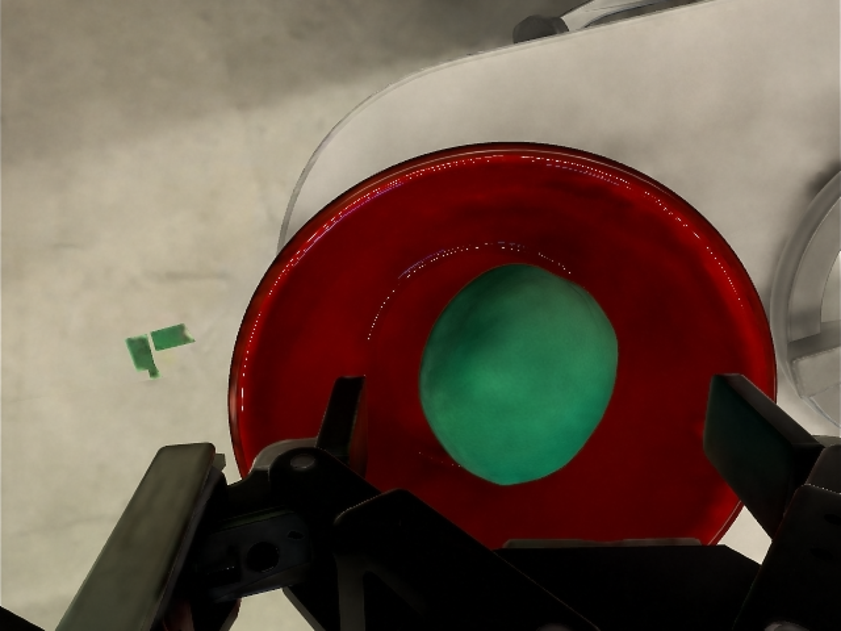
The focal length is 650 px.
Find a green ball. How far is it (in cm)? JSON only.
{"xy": [556, 343], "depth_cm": 17.6}
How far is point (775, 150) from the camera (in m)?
0.243
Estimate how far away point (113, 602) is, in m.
0.079
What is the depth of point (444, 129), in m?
0.243
